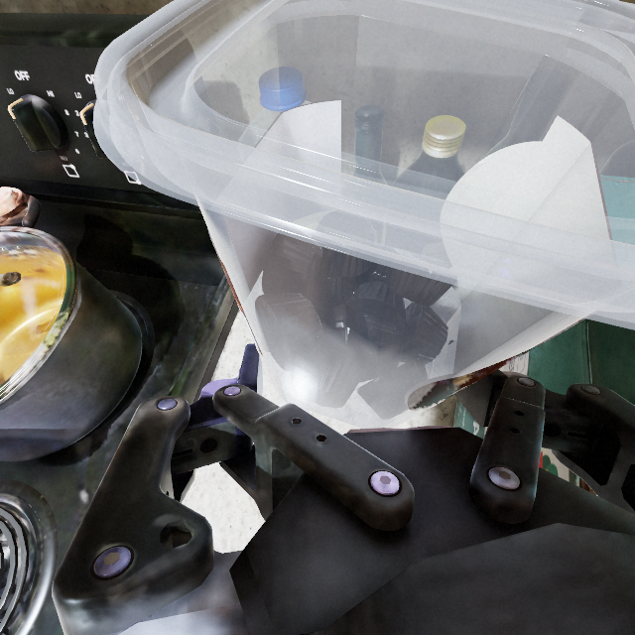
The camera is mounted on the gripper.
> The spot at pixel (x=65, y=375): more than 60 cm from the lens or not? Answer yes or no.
No
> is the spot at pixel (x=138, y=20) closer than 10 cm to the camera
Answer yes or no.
No
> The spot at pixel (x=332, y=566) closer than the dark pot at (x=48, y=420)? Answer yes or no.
Yes
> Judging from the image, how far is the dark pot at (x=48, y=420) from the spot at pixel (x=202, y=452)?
32.5 cm
